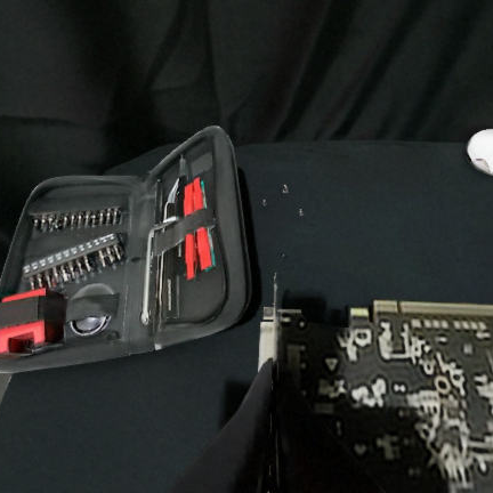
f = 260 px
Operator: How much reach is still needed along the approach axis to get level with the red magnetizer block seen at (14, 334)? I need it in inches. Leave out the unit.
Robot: 3.1
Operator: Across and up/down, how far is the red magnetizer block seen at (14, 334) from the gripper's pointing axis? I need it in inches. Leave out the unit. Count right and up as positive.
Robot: (-7.2, -1.4)
